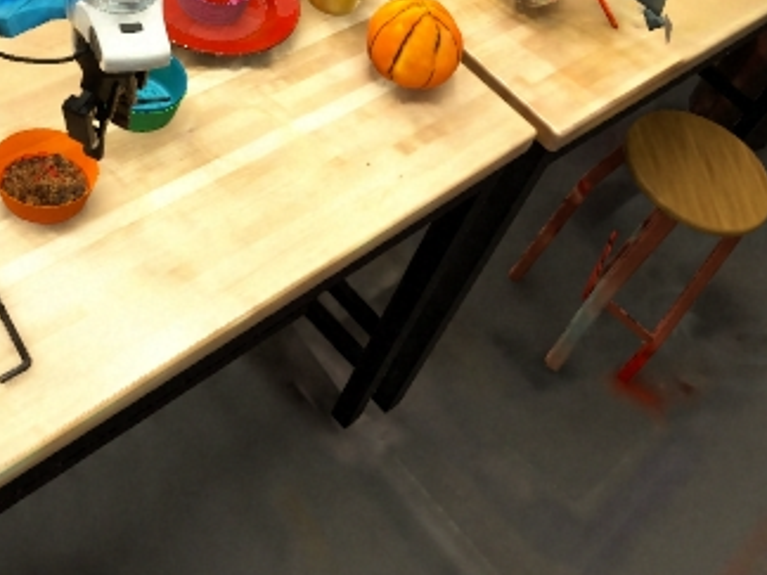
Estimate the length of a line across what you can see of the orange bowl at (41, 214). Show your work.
True span: about 12.4 cm
Edge pixels: (6, 137), (80, 211)
Apparent span = sqrt((80 - 6)^2 + (211 - 137)^2) = 105 px
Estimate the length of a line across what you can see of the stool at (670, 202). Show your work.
True span: about 58.1 cm
Edge pixels: (565, 327), (730, 132)
Apparent span = sqrt((730 - 565)^2 + (327 - 132)^2) = 255 px
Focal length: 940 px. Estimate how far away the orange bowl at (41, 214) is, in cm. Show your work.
Depth = focal length * true span / apparent span = 940 * 12.4 / 105 = 111.0 cm
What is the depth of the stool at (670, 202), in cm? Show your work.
Depth = focal length * true span / apparent span = 940 * 58.1 / 255 = 214.2 cm
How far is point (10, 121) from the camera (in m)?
1.160
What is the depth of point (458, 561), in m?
2.032
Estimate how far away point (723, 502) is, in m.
2.291
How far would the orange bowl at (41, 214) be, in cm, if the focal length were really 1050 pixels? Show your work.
Depth = focal length * true span / apparent span = 1050 * 12.4 / 105 = 124.0 cm
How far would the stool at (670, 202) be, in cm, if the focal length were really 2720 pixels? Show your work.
Depth = focal length * true span / apparent span = 2720 * 58.1 / 255 = 619.7 cm
